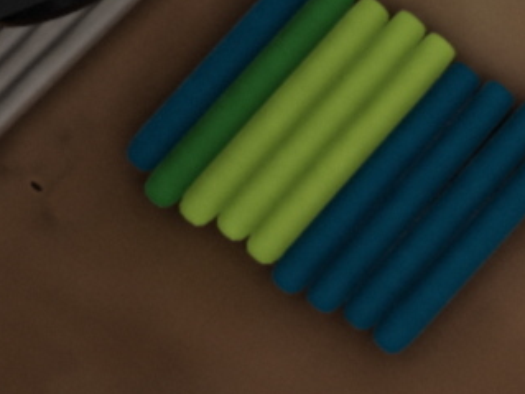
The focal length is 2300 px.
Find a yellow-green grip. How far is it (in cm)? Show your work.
Location: (255, 193)
Endpoints: (224, 234), (416, 17)
Size in the image = sqrt((416 - 224)^2 + (234 - 17)^2) = 290 px
Physical size ≈ 10.3 cm
Depth = focal length * physical size / size in the image = 2300 * 10.3 / 290 = 81.7 cm
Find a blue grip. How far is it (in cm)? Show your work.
Location: (455, 86)
Endpoints: (279, 286), (470, 68)
Size in the image = sqrt((470 - 279)^2 + (286 - 68)^2) = 290 px
Physical size ≈ 10.2 cm
Depth = focal length * physical size / size in the image = 2300 * 10.2 / 290 = 80.9 cm
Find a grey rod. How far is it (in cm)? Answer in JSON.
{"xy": [99, 25], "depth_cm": 81.6}
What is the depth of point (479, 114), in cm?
80.9
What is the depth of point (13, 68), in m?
0.810
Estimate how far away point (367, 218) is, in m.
0.801
